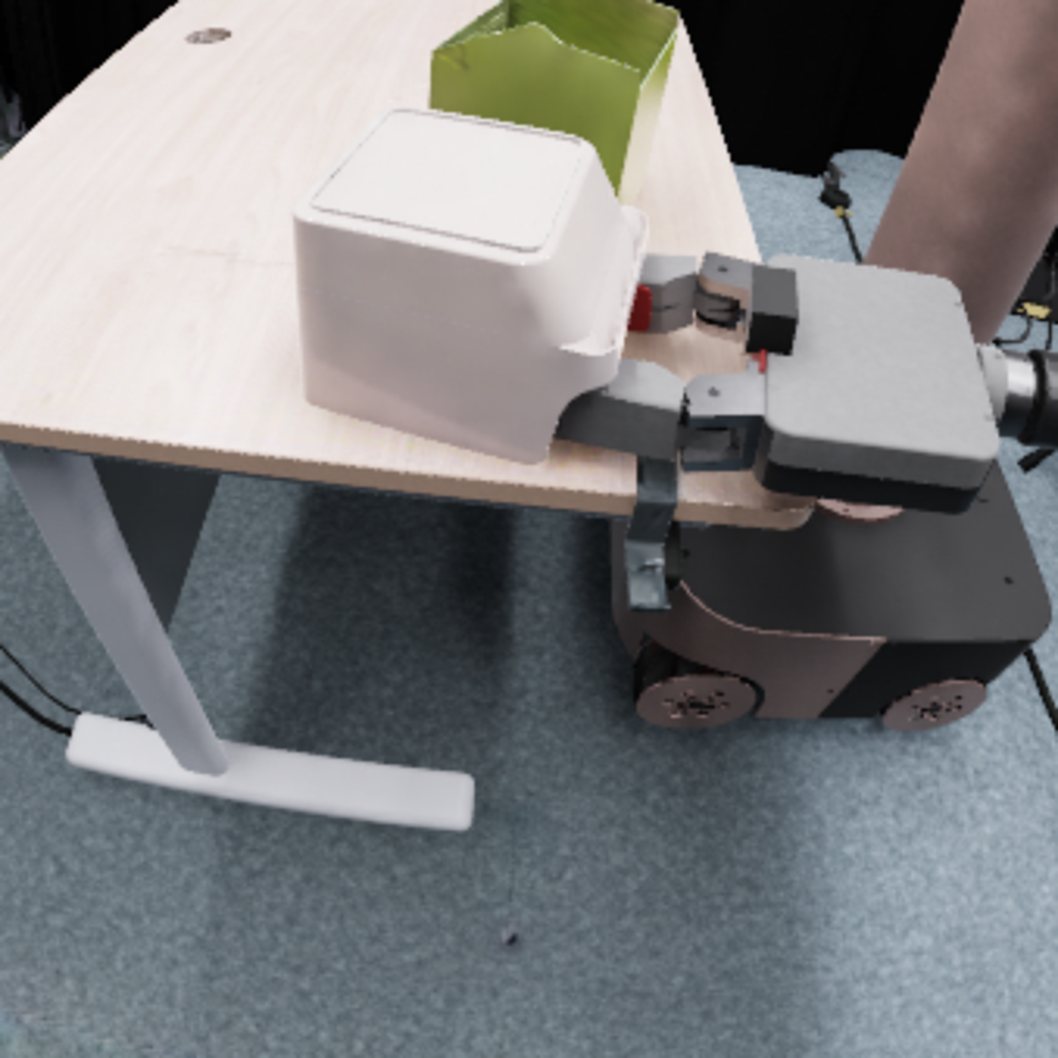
Operator: Ignore everything else; how wide is the white container at x=482, y=257? Tell me briefly.
Robot: Close to 160 millimetres.
Operator: Please tell me the depth of the white container at x=482, y=257 as seen from the camera. Tell me briefly.
Robot: About 333 millimetres from the camera.
